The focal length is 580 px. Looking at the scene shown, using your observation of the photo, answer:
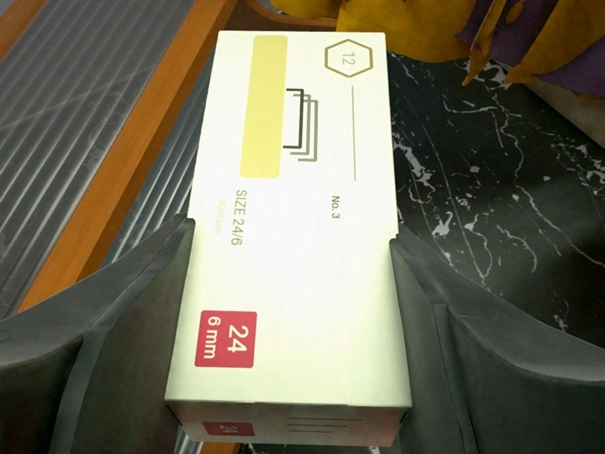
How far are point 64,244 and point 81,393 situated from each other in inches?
7.30

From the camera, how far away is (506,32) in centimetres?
31.5

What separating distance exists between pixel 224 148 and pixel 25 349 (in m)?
0.086

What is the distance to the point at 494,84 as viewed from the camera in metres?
0.456

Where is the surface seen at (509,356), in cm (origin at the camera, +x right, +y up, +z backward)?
(2.6, -1.6, -7.1)

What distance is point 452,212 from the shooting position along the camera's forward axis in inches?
15.72

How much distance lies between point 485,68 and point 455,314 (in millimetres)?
422

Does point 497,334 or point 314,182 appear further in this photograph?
point 314,182

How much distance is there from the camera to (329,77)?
161 millimetres

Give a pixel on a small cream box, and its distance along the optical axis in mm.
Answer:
(300, 291), 125 mm

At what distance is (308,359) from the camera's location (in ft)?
0.384

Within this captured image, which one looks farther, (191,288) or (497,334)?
(191,288)

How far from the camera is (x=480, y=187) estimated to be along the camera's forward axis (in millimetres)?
407

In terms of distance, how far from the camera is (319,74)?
6.36 inches

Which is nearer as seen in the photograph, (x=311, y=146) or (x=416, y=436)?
(x=416, y=436)

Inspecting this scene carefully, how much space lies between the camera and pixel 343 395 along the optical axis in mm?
113

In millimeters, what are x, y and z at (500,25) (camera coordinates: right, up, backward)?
(107, 109, -312)

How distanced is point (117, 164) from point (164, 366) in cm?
16.9
